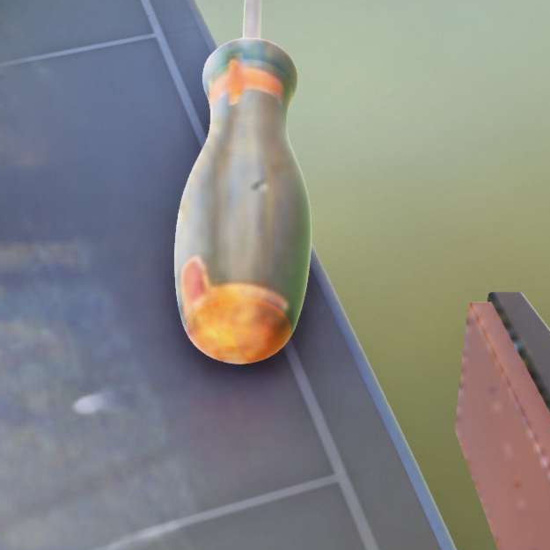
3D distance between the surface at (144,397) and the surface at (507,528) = 159 mm.
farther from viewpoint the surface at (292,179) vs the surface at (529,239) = The surface at (529,239).
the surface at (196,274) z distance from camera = 253 mm.
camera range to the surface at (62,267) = 291 mm.
